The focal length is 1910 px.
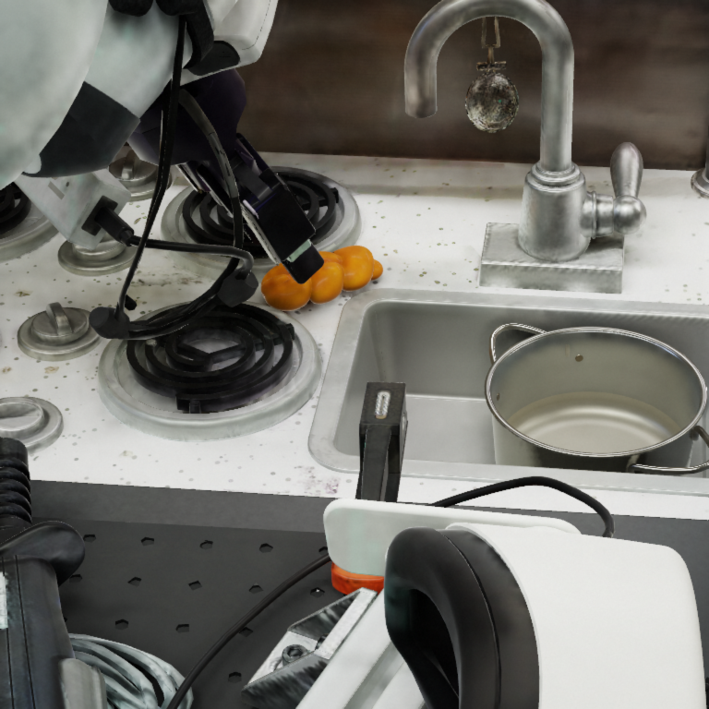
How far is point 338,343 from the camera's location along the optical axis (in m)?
1.174

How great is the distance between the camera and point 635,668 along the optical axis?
52.9cm

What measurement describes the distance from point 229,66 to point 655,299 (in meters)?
0.343

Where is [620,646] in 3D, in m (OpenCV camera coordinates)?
(0.075, 0.082, 0.535)

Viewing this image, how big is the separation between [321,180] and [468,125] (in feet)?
0.370

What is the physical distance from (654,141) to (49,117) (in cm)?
101.8

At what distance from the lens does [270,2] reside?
101.5cm

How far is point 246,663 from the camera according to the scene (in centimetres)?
74.2

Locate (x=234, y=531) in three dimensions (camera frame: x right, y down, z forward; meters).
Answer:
(-0.051, 0.075, 0.806)

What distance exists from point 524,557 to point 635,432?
646 millimetres

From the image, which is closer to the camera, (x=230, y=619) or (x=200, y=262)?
(x=230, y=619)

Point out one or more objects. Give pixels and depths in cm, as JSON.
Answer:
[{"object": "hanging utensil", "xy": [486, 99], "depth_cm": 126.9}, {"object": "hob knob", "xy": [49, 326], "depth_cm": 118.3}, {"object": "tap lever", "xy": [629, 211], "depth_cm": 119.9}, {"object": "black cord", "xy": [203, 659], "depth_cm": 72.4}, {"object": "tap spout", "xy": [420, 83], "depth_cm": 115.1}]

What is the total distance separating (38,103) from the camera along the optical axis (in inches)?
13.40

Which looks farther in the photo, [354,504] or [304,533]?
[304,533]

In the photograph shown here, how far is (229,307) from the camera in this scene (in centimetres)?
118.4

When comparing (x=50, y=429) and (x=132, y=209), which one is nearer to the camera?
(x=50, y=429)

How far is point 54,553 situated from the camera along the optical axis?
2.432 feet

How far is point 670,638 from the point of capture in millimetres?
539
